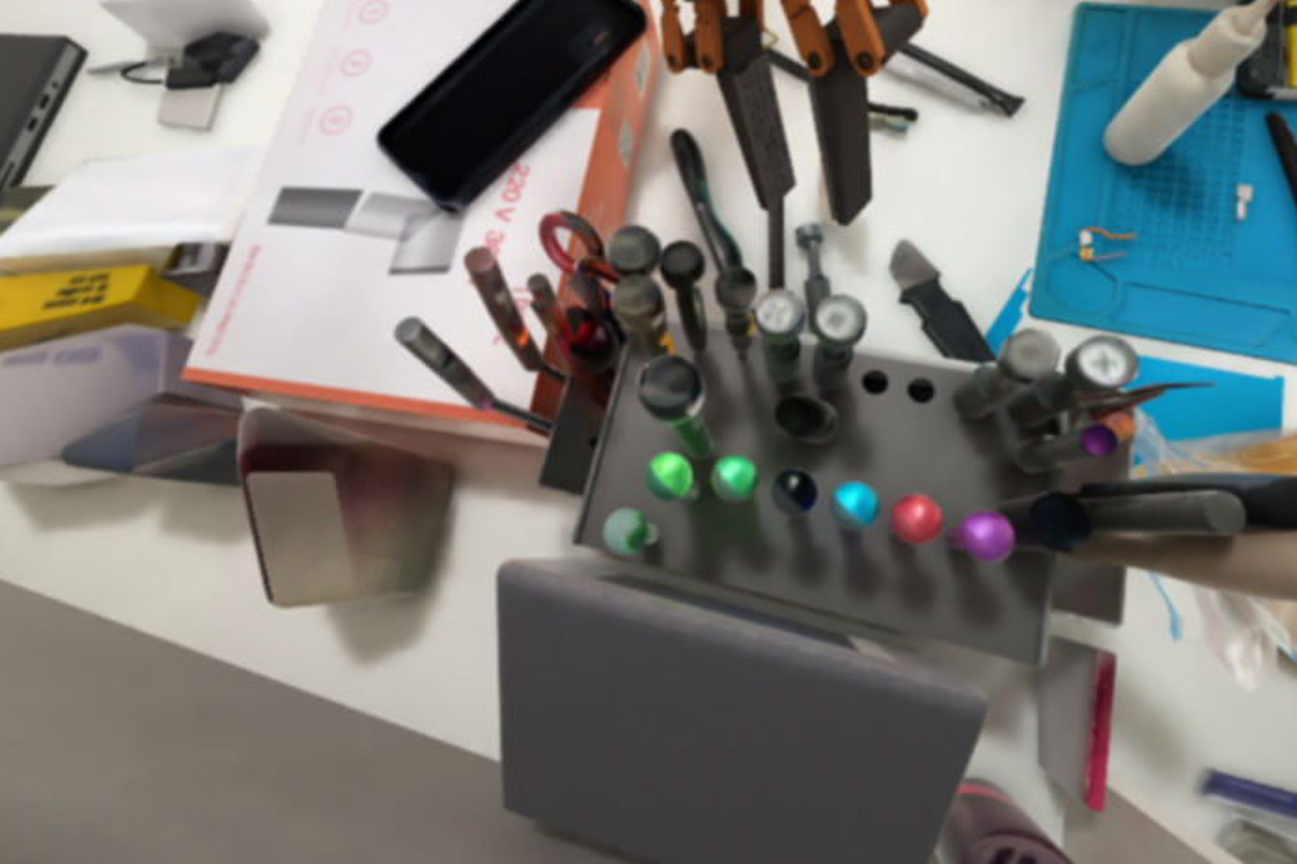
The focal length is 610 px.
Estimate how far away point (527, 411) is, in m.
0.30
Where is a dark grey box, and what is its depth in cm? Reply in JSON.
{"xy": [758, 756], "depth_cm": 20.8}
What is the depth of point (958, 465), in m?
0.25
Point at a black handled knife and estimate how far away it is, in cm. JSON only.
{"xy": [960, 336], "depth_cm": 35.0}
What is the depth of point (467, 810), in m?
0.28
